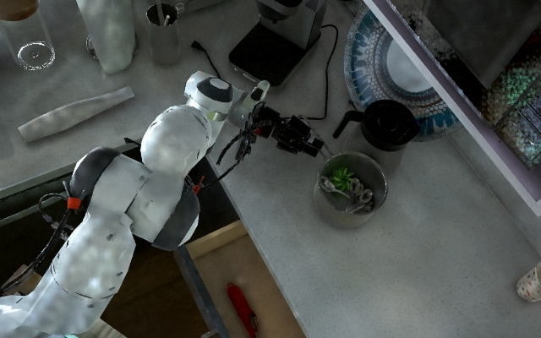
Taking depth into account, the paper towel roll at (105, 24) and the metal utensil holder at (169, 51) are 0.6 feet apart.
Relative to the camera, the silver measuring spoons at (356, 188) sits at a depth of 4.5 feet.
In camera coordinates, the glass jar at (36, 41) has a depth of 4.5 feet.
